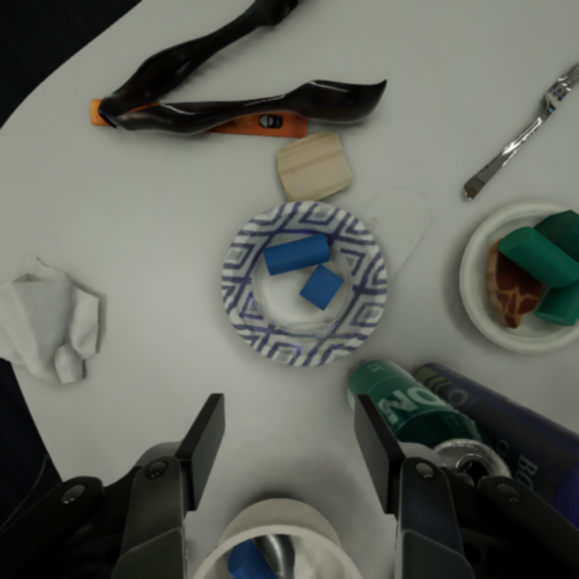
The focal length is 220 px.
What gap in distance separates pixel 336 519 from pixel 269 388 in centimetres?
16.5

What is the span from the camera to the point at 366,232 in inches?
7.71

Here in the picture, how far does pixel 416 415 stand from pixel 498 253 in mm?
195

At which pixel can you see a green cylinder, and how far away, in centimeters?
[560,268], 19.9 centimeters

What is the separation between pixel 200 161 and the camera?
23.5cm

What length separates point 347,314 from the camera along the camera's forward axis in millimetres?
223

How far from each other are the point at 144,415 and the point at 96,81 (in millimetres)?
355

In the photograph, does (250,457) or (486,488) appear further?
(250,457)

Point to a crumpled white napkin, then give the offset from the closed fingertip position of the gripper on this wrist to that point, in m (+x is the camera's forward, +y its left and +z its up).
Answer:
(47, 298), offset (0.095, 0.229, 0.051)

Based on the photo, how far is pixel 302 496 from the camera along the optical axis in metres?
0.245

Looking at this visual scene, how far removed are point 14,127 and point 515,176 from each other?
0.529 m

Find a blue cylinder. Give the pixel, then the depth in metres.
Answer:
(310, 250), 0.206 metres

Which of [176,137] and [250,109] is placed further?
[176,137]

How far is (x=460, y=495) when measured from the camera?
63 millimetres

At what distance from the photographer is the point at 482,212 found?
238 mm

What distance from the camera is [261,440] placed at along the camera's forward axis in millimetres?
243

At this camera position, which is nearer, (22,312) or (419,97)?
(22,312)

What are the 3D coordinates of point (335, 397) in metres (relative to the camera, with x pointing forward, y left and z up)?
(0.243, -0.050, -0.118)

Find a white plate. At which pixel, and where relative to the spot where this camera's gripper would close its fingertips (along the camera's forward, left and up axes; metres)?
(498, 226), offset (0.109, -0.211, 0.124)

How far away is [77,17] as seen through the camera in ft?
3.123

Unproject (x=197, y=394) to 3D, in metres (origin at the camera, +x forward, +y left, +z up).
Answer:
(0.241, 0.099, -0.114)
